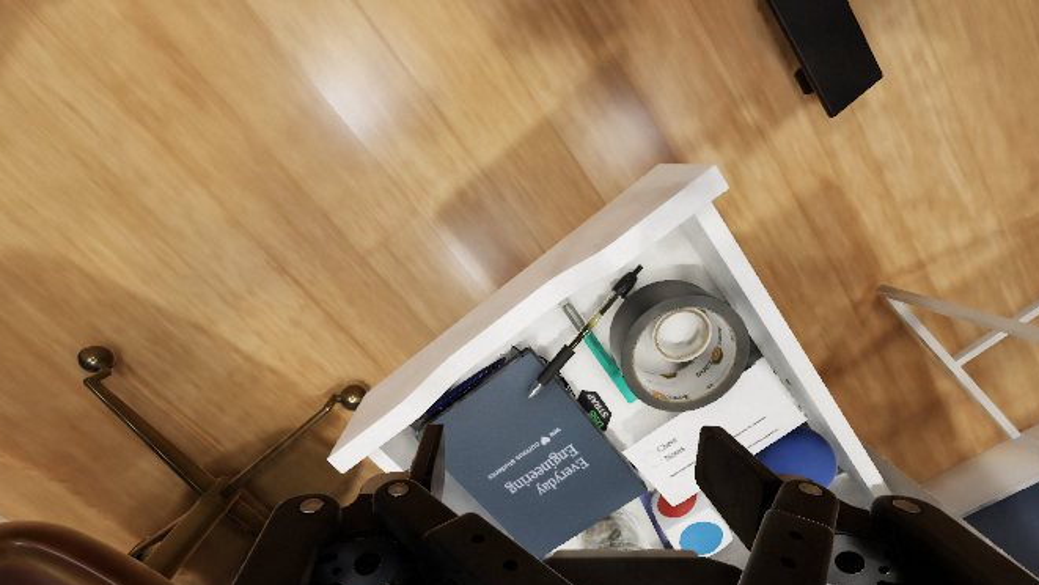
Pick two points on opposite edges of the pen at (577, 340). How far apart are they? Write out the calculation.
Real size ≈ 14.3 cm
Edges: (528, 399), (641, 265)
Size in pixels = √((641 − 528)² + (399 − 265)²) = 175 px
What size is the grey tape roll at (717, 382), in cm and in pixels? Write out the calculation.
Real size ≈ 10.8 cm
Edges: (628, 296), (726, 393)
Size in pixels = √((726 − 628)² + (393 − 296)²) = 138 px
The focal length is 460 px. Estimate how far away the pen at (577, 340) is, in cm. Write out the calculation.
Distance from the camera = focal length × real size ÷ size in pixels = 460 × 14.3 ÷ 175 = 37.6 cm
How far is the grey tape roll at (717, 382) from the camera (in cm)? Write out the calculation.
Distance from the camera = focal length × real size ÷ size in pixels = 460 × 10.8 ÷ 138 = 36.0 cm
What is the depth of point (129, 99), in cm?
78.0
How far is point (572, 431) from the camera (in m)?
0.403
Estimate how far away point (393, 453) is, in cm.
38.6
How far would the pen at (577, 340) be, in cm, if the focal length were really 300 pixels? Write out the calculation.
Distance from the camera = focal length × real size ÷ size in pixels = 300 × 14.3 ÷ 175 = 24.5 cm
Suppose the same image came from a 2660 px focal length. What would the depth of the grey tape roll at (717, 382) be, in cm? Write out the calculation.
Distance from the camera = focal length × real size ÷ size in pixels = 2660 × 10.8 ÷ 138 = 208.2 cm
